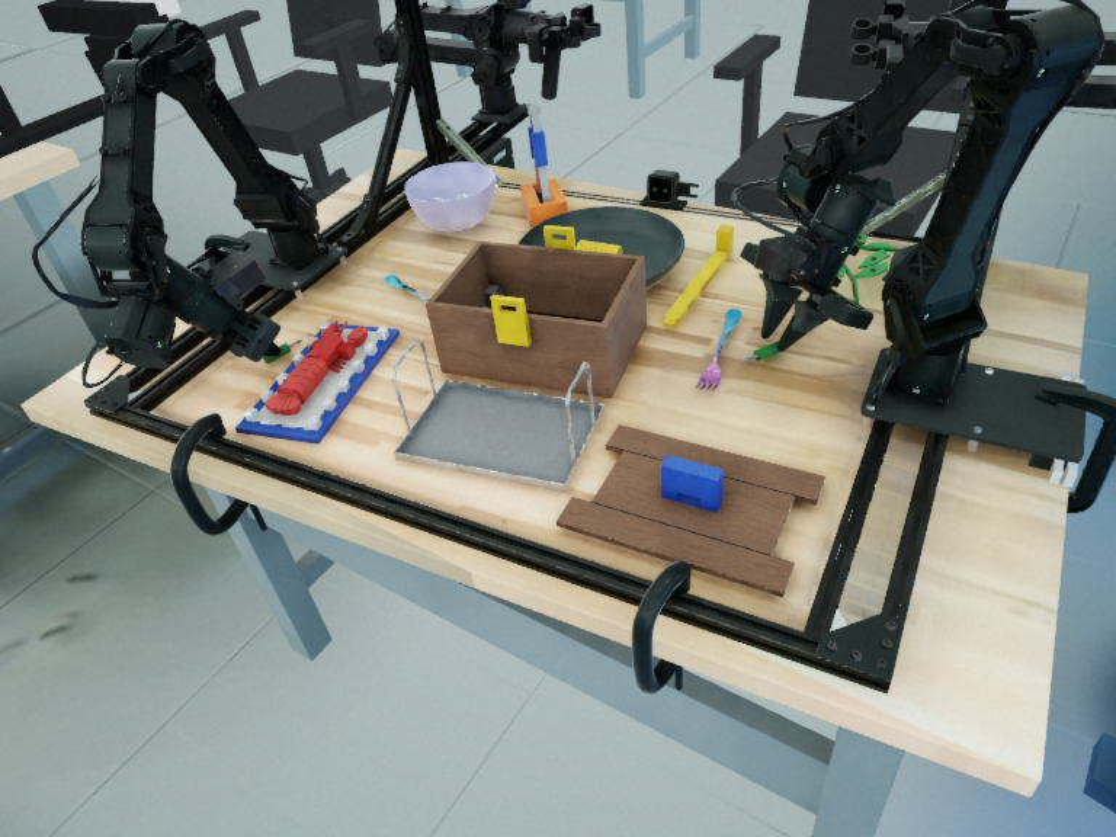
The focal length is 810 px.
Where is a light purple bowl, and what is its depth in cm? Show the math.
Location: (480, 186)
Opposite edges: (406, 196), (493, 196)
Span in the image = 493 − 406 = 87 px
Physical span ≈ 13.8 cm
Distance = focal length × physical span / span in the image = 810 × 13.8 / 87 = 128.5 cm
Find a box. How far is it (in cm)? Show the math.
Location: (552, 289)
Opposite edges: (437, 289), (646, 321)
Span in the image = √((646 − 437)² + (321 − 289)²) = 211 px
Physical span ≈ 27.0 cm
Distance = focal length × physical span / span in the image = 810 × 27.0 / 211 = 103.6 cm
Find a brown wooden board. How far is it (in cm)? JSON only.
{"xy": [740, 529], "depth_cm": 79.5}
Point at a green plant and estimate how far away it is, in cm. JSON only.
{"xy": [871, 271], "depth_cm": 107.1}
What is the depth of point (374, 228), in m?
1.37
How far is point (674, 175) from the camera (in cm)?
131.7
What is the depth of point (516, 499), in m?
0.88
